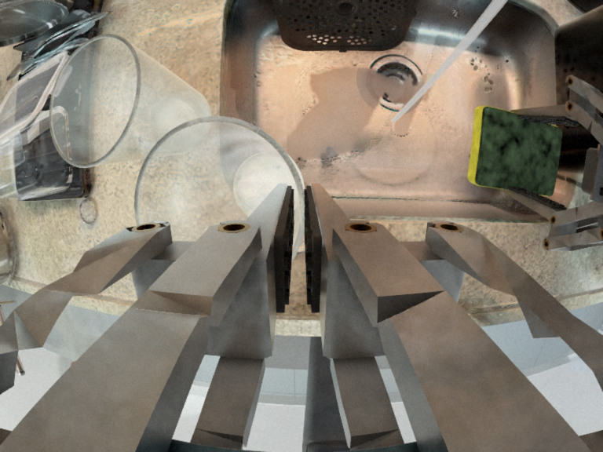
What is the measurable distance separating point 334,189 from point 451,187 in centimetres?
19.1

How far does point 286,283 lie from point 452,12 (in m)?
0.442

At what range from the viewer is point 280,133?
415mm

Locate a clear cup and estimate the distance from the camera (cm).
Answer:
(117, 122), 20.3 cm

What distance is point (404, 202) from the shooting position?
37.8 centimetres

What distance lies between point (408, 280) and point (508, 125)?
25.1cm

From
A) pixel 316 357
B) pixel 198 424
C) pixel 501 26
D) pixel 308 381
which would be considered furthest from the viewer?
pixel 316 357

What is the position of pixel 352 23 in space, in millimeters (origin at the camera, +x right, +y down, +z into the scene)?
(70, -275, 317)

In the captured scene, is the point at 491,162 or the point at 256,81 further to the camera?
the point at 256,81

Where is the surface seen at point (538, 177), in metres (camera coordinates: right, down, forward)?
(0.225, -0.046, 0.204)

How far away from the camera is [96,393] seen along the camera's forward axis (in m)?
0.014

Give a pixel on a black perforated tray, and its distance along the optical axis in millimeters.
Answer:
[387, 41], 347 millimeters

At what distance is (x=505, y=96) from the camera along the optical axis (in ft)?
1.191

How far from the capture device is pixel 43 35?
0.699ft

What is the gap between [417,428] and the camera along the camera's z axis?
0.61 inches

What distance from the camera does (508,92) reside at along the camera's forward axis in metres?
0.357

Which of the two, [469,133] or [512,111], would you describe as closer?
[512,111]

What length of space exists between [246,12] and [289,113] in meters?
0.166

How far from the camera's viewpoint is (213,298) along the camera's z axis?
0.028 metres
